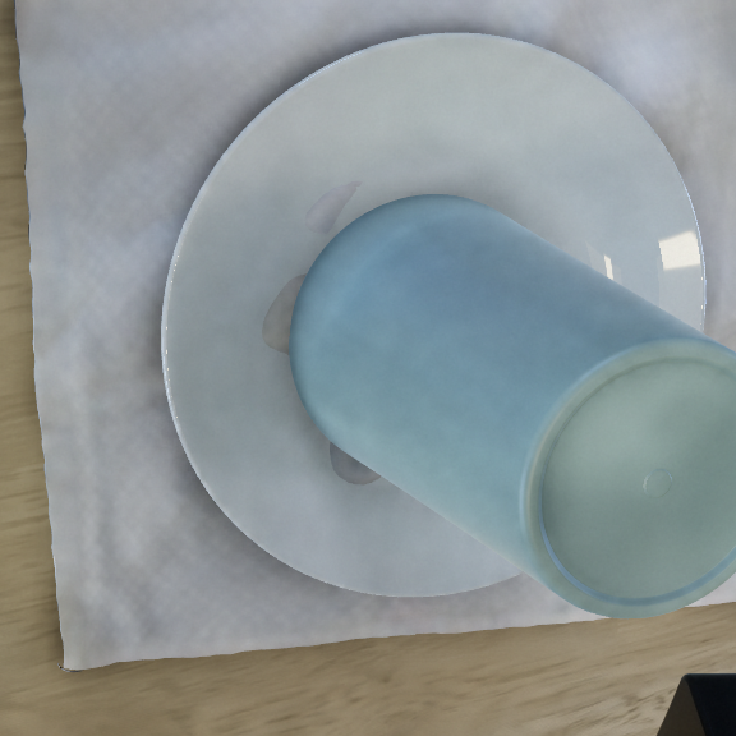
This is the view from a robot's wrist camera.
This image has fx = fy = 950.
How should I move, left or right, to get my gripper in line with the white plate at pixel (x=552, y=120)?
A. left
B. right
B.
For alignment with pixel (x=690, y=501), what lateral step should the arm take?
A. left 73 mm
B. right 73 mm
B.
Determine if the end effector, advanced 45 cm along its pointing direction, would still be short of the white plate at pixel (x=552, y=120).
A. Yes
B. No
B.
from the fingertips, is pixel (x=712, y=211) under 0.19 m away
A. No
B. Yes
A.
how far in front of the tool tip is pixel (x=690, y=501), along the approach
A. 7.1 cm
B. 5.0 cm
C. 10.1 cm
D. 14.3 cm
B.
